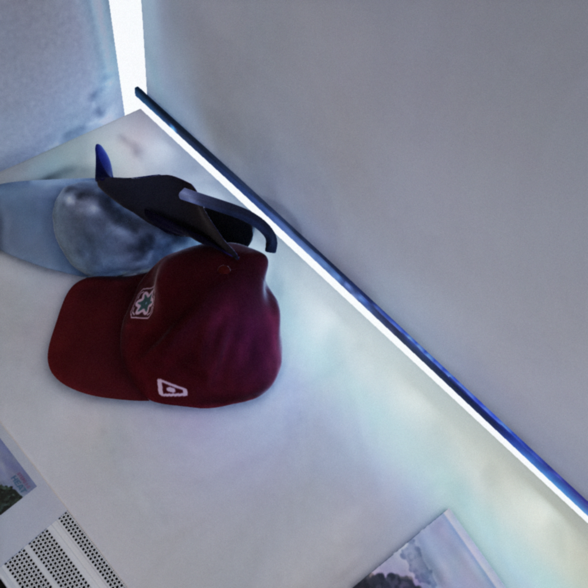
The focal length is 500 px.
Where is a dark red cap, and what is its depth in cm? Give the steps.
Pixel: (173, 353)
Endpoints: (51, 336), (280, 321)
Size in pixels = √((280 - 51)² + (336 - 321)²) = 229 px
Actual size ≈ 26.7 cm
Depth = focal length · actual size / size in pixels = 500 · 26.7 / 229 = 58.3 cm
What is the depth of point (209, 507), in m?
0.527
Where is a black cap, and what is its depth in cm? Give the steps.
Pixel: (180, 213)
Endpoints: (95, 169), (274, 252)
Size in pixels = √((274 - 95)² + (252 - 169)²) = 197 px
Actual size ≈ 23.5 cm
Depth = focal length · actual size / size in pixels = 500 · 23.5 / 197 = 59.6 cm
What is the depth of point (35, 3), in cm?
56.8
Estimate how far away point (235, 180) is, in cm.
69.9
